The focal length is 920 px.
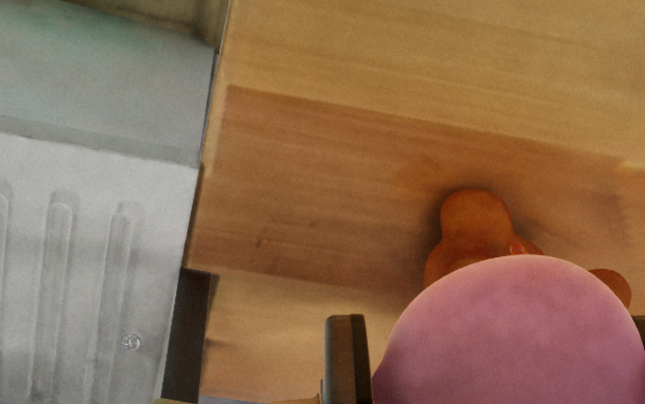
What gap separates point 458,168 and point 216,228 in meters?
0.072

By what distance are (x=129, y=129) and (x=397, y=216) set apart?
0.082 m

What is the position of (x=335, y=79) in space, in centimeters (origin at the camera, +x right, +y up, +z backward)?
(0.4, 3.2, -24.3)

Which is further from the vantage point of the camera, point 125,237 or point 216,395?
point 216,395

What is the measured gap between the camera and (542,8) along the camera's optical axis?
235 millimetres

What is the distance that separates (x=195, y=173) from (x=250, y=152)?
0.017 metres

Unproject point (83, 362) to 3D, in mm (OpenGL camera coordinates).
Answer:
(-75, -51, -292)

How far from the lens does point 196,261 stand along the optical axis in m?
0.272

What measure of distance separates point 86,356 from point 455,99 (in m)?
0.141

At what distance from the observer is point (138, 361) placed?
0.293m

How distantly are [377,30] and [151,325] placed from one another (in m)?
0.117

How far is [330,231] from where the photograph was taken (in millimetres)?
269

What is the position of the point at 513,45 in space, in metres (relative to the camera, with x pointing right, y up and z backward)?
(0.050, 0.041, -0.240)

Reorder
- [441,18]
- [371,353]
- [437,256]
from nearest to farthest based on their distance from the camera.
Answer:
1. [441,18]
2. [437,256]
3. [371,353]

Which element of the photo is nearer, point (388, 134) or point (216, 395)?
point (388, 134)

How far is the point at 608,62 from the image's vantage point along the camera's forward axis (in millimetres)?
244

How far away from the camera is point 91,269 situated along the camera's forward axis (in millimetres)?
273

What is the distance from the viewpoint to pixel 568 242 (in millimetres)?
275

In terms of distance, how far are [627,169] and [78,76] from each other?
169mm

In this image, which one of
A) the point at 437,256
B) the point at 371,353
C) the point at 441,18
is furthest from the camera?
the point at 371,353

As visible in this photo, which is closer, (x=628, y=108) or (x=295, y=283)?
(x=628, y=108)

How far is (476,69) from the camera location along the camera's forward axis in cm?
24.3

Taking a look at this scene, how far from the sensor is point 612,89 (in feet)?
0.814
